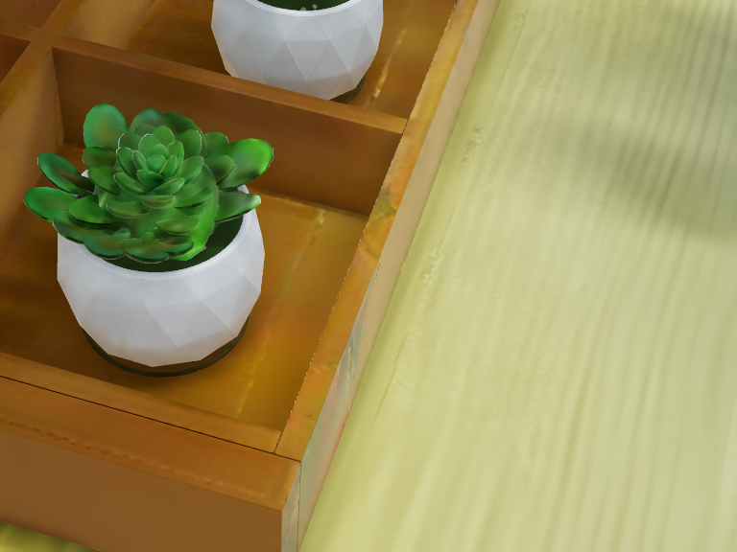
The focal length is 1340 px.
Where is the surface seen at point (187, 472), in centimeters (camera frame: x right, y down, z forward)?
(-4.5, 4.9, 32.9)

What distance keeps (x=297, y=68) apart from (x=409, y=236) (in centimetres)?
7.1

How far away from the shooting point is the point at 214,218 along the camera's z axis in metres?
0.37

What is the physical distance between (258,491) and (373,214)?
0.10 meters

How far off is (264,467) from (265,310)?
94mm

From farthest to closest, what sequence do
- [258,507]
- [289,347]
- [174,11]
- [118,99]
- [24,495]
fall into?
1. [174,11]
2. [118,99]
3. [289,347]
4. [24,495]
5. [258,507]

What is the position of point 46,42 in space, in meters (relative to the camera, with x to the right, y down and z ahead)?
(-0.104, -0.076, 0.432)

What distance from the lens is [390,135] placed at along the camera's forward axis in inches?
16.44

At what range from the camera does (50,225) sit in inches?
17.11

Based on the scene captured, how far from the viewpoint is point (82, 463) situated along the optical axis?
33.4 cm

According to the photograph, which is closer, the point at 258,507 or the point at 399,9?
the point at 258,507

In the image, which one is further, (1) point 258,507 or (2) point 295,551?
(2) point 295,551

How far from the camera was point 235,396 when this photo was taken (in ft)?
1.30

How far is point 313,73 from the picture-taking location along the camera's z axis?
0.46 meters

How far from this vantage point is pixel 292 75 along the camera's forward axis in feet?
1.50

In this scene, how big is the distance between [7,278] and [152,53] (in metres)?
0.12

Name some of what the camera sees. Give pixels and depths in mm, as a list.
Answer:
- succulent (169, 190): 359 mm

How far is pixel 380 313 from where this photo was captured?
16.35 inches
